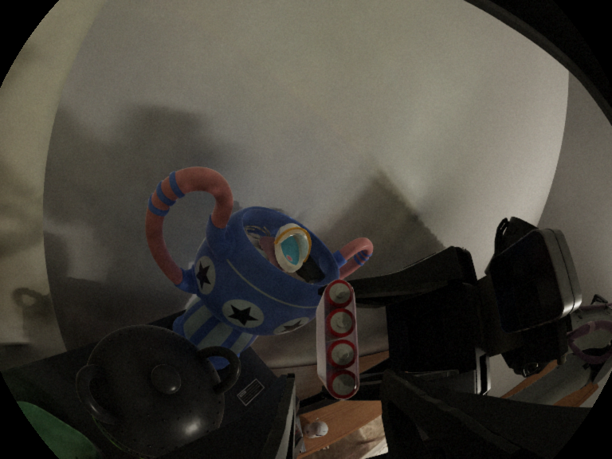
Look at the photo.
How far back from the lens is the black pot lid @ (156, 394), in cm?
approx. 10.7 centimeters
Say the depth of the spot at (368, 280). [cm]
approx. 10.4 centimeters
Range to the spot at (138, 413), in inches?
approx. 3.5 inches
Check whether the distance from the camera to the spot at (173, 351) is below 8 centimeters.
no
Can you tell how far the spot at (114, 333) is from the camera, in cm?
approx. 12.8 centimeters
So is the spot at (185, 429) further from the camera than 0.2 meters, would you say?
no
